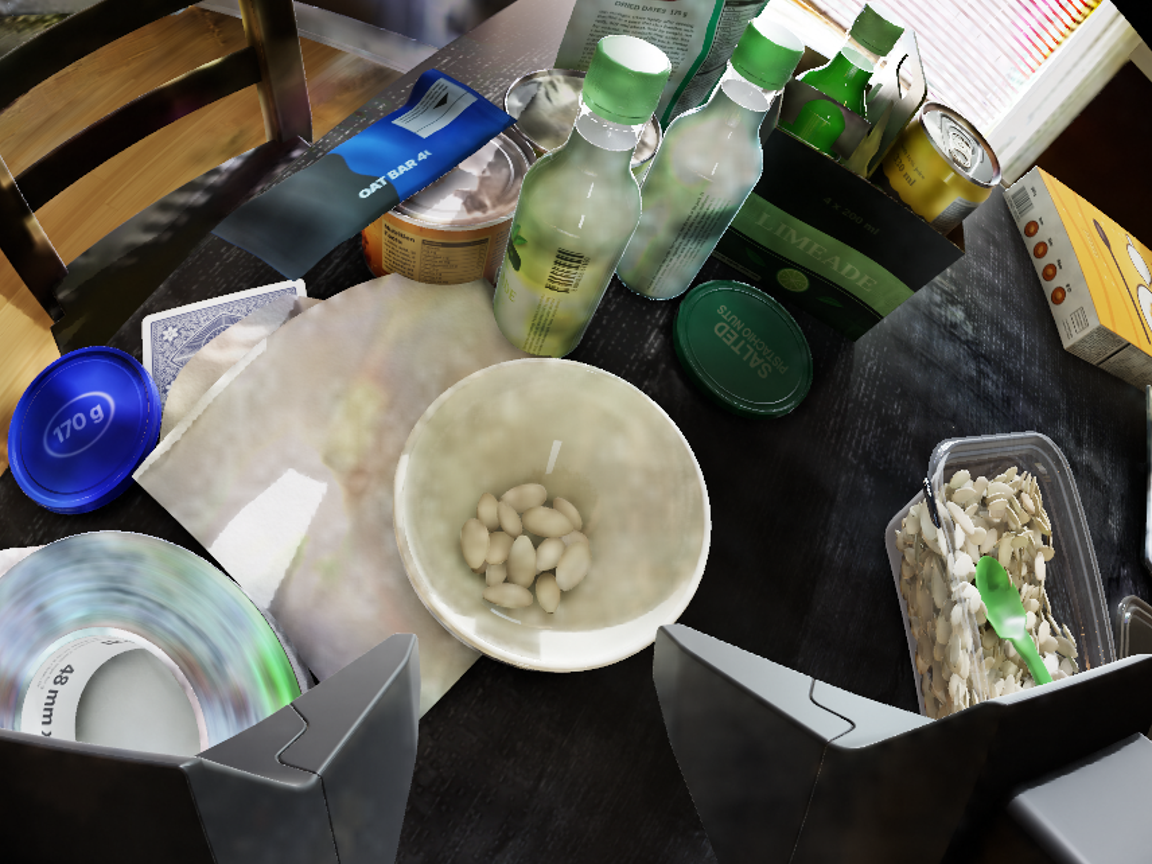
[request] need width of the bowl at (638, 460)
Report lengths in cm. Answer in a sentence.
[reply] The bowl at (638, 460) measures 11.4 centimeters across.
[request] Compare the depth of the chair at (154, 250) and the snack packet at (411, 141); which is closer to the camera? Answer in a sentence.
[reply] Weighing the chair at (154, 250) against the snack packet at (411, 141) for camera distance, the nearer is the snack packet.
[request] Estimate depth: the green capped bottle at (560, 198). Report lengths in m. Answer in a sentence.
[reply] From the viewpoint of this photo, the green capped bottle at (560, 198) is 0.216 meters away.
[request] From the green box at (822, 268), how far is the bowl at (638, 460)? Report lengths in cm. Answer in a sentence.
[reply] The actual distance between the green box at (822, 268) and the bowl at (638, 460) is close to 17.7 centimeters.
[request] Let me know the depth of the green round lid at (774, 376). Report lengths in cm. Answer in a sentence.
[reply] The green round lid at (774, 376) has a depth from the camera of 32.7 centimeters.
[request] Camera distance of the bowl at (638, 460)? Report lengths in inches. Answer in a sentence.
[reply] Looking through the camera, the bowl at (638, 460) is about 10.2 inches away.
